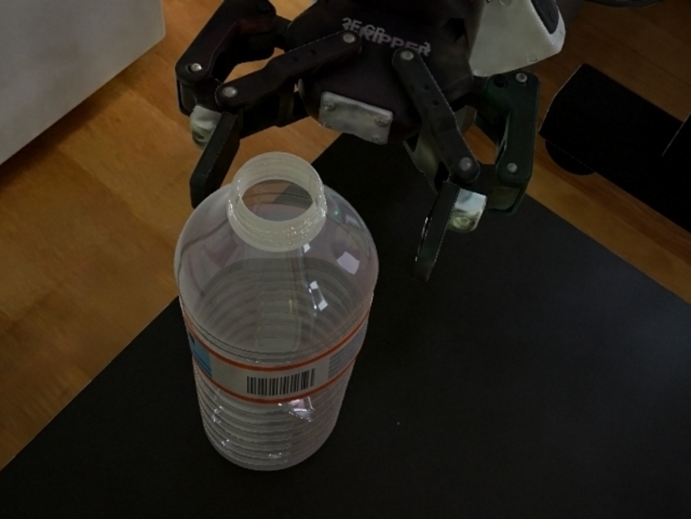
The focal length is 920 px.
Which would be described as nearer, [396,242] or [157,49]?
[396,242]

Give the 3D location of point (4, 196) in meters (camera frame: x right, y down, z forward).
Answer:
(-0.363, -0.067, 0.984)

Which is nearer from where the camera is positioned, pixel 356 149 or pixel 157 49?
pixel 356 149

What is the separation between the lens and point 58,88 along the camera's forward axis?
0.953m

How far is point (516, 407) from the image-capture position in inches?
17.52

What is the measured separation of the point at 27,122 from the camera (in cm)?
94.6

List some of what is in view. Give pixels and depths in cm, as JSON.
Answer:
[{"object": "clear plastic water bottle", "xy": [290, 328], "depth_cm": 28.1}]

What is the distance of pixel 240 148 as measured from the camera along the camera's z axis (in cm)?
103.9

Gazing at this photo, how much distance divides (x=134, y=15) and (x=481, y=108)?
675 mm

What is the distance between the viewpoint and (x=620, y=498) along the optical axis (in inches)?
16.84

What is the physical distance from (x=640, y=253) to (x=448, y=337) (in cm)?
62.6

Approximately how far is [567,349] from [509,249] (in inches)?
2.43

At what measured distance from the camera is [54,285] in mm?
939

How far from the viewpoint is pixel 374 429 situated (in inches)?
17.06

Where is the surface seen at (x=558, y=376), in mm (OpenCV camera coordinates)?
(105, 58, 455)

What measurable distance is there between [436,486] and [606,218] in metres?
0.680

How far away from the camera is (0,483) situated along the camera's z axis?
0.407m

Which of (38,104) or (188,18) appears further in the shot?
(188,18)
